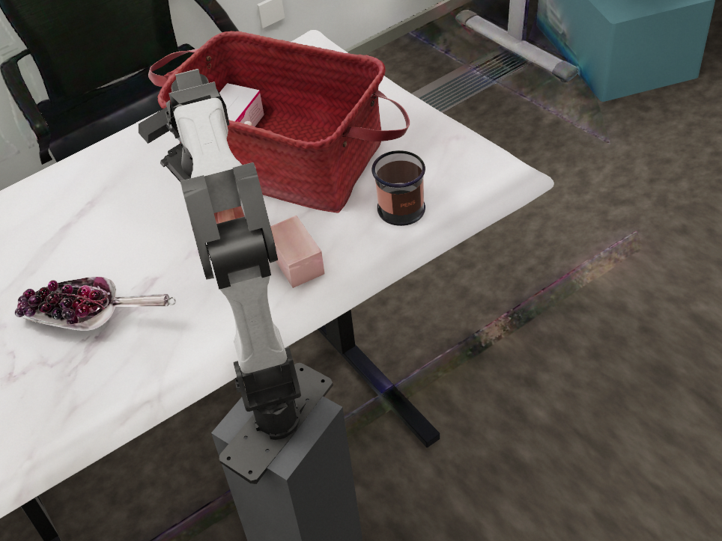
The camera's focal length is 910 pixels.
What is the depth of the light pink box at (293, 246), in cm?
155.8
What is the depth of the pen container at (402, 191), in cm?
160.2
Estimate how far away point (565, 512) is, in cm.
191.9
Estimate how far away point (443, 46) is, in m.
3.190
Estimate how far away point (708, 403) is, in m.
2.056
